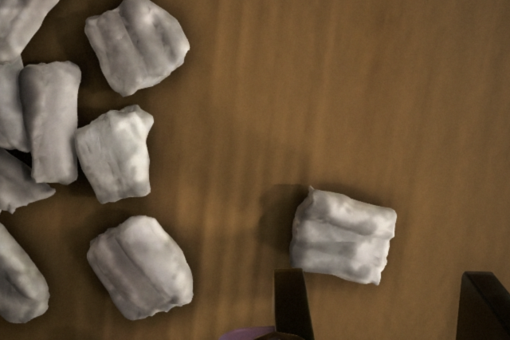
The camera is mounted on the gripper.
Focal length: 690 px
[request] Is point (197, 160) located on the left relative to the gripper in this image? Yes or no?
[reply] Yes.
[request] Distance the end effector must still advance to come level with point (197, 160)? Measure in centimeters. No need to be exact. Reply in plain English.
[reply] In the gripper's forward direction, the gap from the tips to point (197, 160) measures 3 cm.
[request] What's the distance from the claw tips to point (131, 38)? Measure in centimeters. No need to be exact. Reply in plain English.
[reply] The separation between the fingertips and point (131, 38) measures 9 cm.
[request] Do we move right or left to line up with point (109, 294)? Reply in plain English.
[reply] The lateral correction needed for point (109, 294) is to the left.
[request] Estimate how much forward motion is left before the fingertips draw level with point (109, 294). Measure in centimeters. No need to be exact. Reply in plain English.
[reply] Along where the gripper points, the separation between its tips and point (109, 294) is 2 cm.
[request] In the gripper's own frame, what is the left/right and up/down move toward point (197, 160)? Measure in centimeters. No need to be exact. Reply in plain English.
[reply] To line the gripper up with point (197, 160) in its own frame, it should move 5 cm to the left and 3 cm up.
